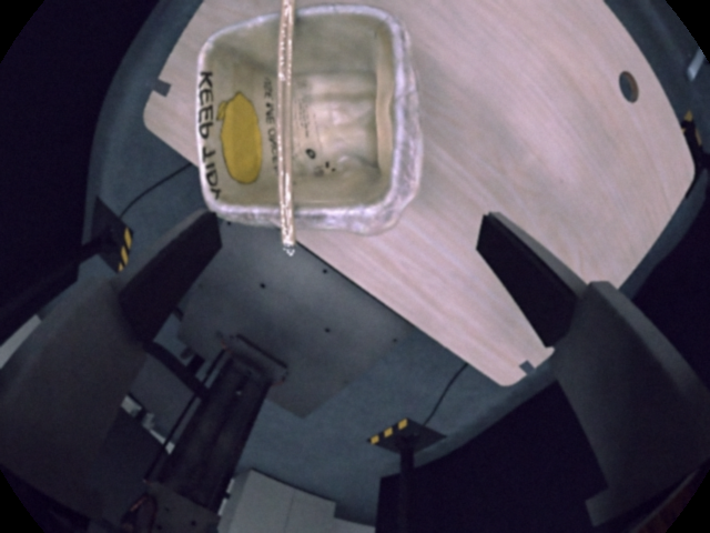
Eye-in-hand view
> The point at (499, 290) further away than the point at (443, 503)? (yes/no)
No.
> Is the point at (110, 116) in excess of 30 cm from the lens? (yes/no)
Yes.
> how far is the point at (499, 290) from the point at (443, 503) in real life
~138 cm.
> How far is the point at (123, 114) from where the picture was taken?
~81 cm.
